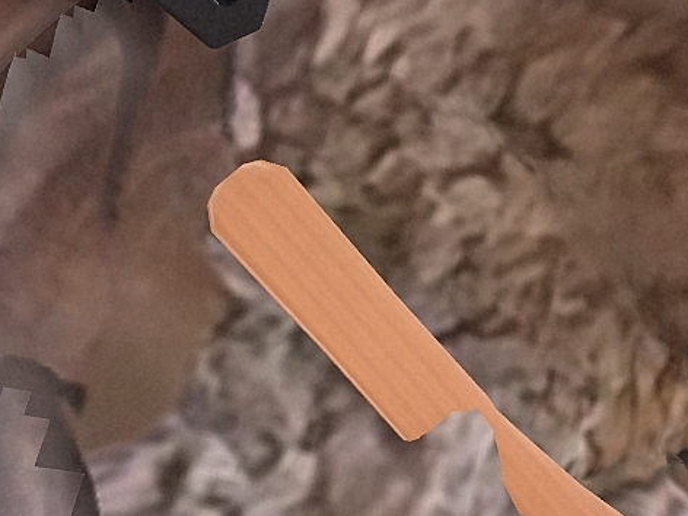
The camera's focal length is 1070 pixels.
Work out how far the light wooden spatula at (284, 257) is from the camera's viewpoint.
About 29 cm.
If I'm looking through this camera, how far away is the spot at pixel (481, 506)?
About 28 cm.
I want to know how far the spot at pixel (411, 29) is from the camera.
About 31 cm.
I'd like to know which is nearer the camera: the spot at pixel (201, 34) or the spot at pixel (516, 165).
The spot at pixel (201, 34).
how far is the light wooden spatula at (284, 257) from the spot at pixel (551, 203) in real life
About 8 cm.
how far away is the spot at pixel (579, 319) from the camera in this shot
About 31 cm.
